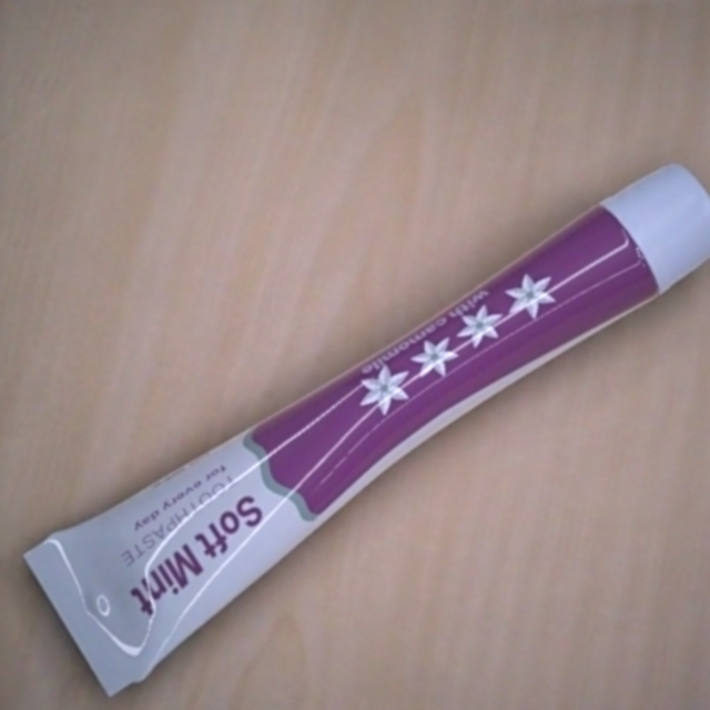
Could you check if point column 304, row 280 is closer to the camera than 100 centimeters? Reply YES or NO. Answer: YES.
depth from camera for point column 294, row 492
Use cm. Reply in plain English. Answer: I'd estimate 59.9 centimeters.
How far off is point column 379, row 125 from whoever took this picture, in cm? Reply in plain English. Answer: Looks like 65.6 centimeters.
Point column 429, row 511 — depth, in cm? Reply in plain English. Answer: Close to 62.2 centimeters.
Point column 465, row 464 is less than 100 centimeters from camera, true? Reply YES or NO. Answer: YES.
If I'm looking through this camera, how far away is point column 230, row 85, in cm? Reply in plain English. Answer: About 66.2 centimeters.
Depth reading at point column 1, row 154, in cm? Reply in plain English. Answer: It's about 65.8 centimeters away.
